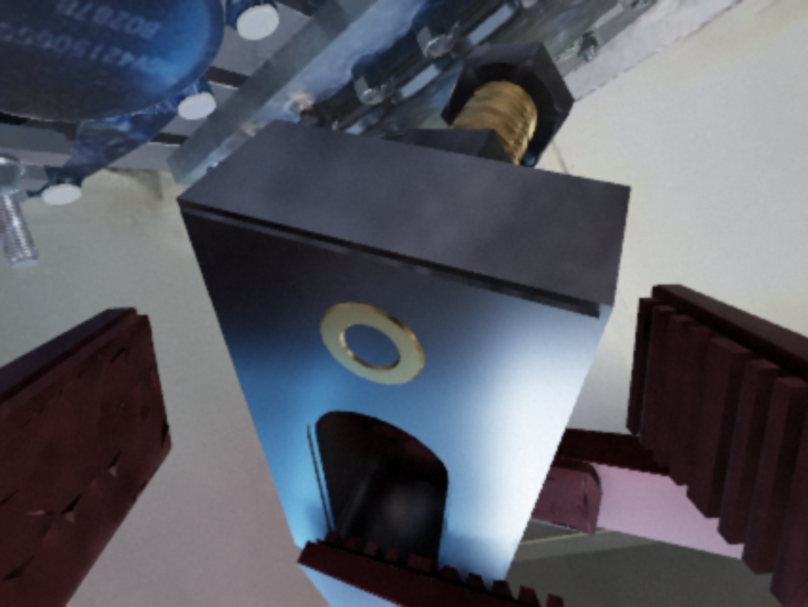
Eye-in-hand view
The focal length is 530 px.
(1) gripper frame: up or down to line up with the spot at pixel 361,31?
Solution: Up.
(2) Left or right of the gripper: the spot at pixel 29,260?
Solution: Left.
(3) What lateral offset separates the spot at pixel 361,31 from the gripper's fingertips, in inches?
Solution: 0.6 in left.
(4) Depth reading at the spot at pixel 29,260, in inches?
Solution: ~10.9 in.
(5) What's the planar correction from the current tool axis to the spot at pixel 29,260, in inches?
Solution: 7.3 in left and 1.1 in down.
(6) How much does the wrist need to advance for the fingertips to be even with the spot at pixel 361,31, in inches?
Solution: ~16.0 in.
